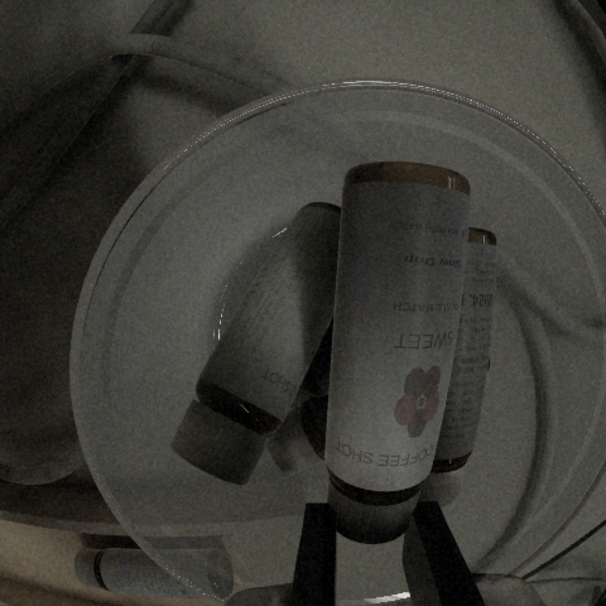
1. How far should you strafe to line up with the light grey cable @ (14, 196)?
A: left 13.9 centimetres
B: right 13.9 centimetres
A
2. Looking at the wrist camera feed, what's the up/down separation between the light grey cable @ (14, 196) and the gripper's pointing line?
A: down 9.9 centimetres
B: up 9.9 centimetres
B
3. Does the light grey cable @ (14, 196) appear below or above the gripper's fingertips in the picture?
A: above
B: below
A
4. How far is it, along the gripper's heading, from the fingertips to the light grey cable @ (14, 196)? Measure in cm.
2.6 centimetres
